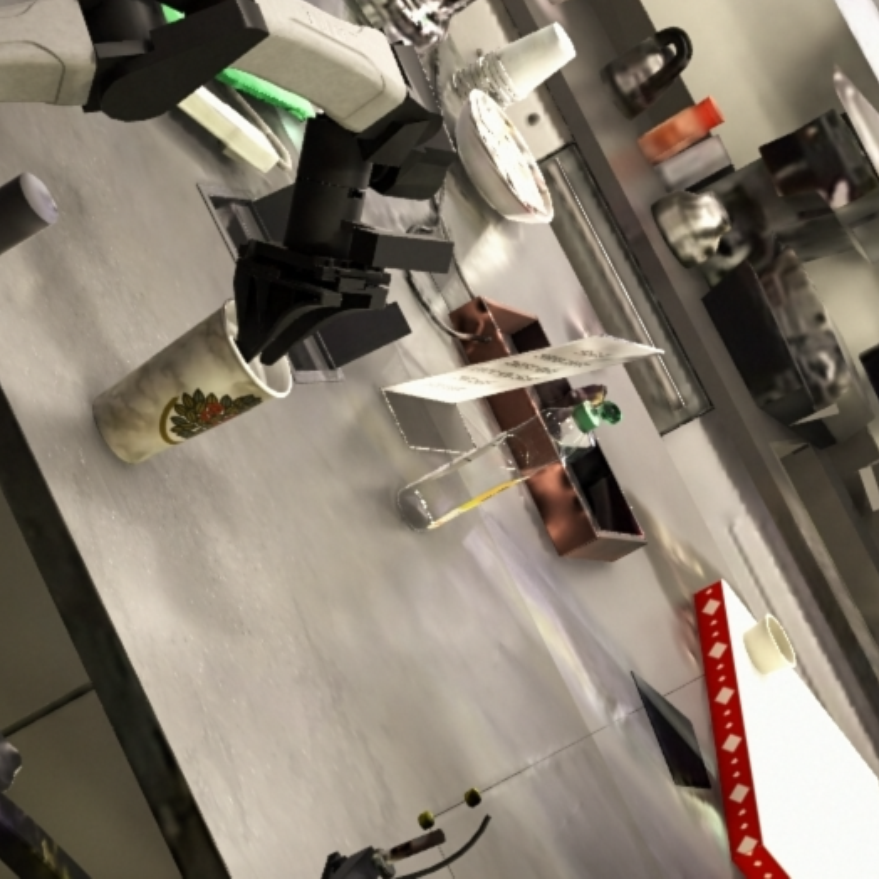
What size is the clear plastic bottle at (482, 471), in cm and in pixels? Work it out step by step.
Actual size ≈ 24.3 cm
Opposite edges: (403, 514), (613, 402)
Size in pixels = sqrt((613 - 403)^2 + (514 - 402)^2) = 238 px
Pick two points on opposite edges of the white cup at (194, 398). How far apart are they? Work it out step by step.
Actual size ≈ 7.5 cm
Opposite edges: (159, 351), (214, 425)
Size in pixels = sqrt((214 - 159)^2 + (425 - 351)^2) = 92 px
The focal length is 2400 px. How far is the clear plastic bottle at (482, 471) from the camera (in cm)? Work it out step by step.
Distance from the camera = focal length * actual size / size in pixels = 2400 * 24.3 / 238 = 245.0 cm
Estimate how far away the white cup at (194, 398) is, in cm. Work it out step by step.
Distance from the camera = focal length * actual size / size in pixels = 2400 * 7.5 / 92 = 195.7 cm
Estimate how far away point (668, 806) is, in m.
2.73
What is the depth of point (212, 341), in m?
1.91
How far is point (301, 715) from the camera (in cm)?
202.8
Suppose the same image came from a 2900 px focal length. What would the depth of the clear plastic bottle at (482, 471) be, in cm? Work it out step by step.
Distance from the camera = focal length * actual size / size in pixels = 2900 * 24.3 / 238 = 296.1 cm
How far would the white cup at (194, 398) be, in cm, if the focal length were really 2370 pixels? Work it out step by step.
Distance from the camera = focal length * actual size / size in pixels = 2370 * 7.5 / 92 = 193.2 cm
